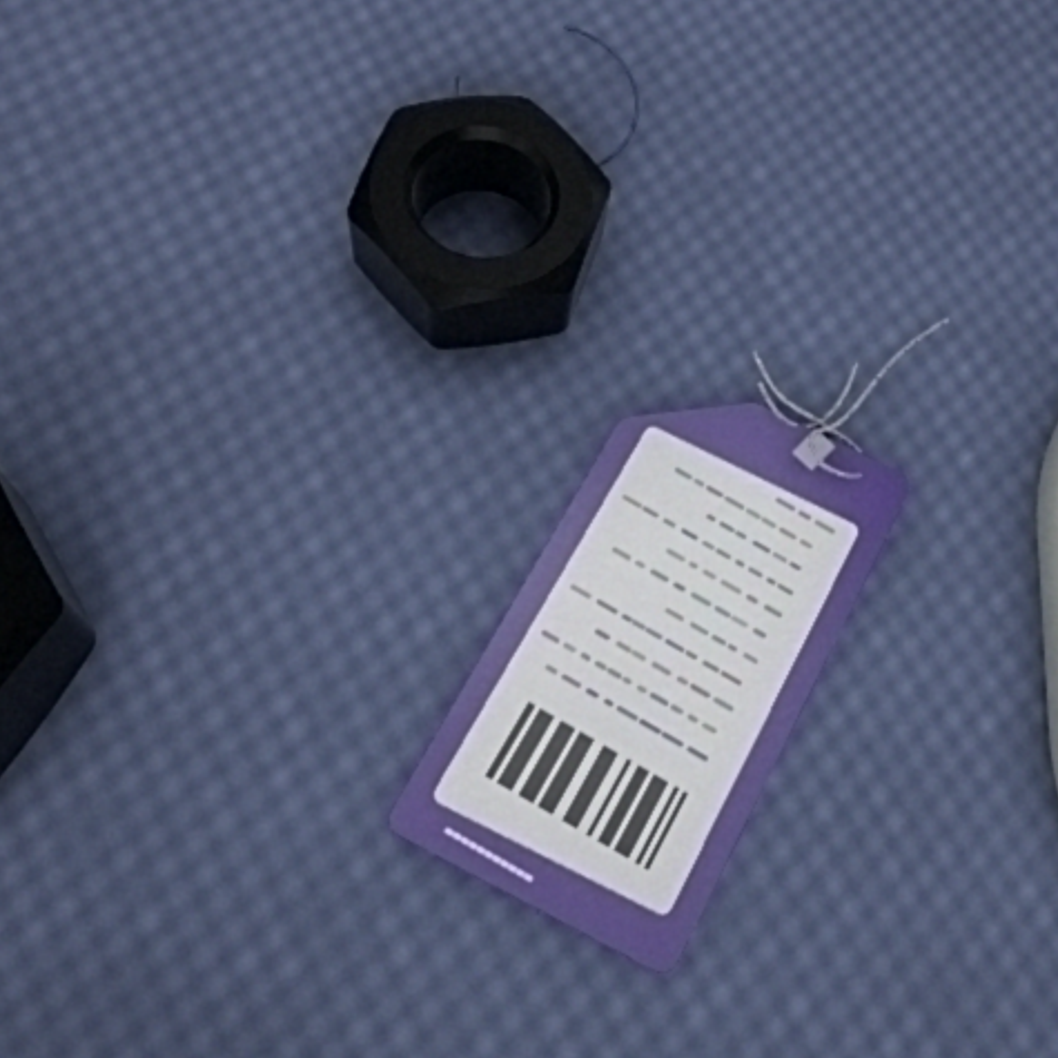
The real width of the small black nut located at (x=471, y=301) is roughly 0.046 meters.
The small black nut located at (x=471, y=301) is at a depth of 0.253 meters.
